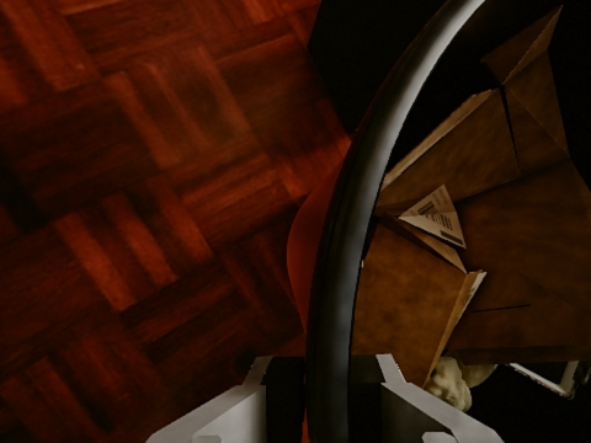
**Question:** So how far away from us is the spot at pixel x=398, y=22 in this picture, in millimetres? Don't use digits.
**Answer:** two hundred twenty millimetres

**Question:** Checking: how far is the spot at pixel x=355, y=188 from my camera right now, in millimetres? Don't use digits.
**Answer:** fifty-seven millimetres

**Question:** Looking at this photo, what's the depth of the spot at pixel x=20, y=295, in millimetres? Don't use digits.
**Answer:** three hundred eighteen millimetres

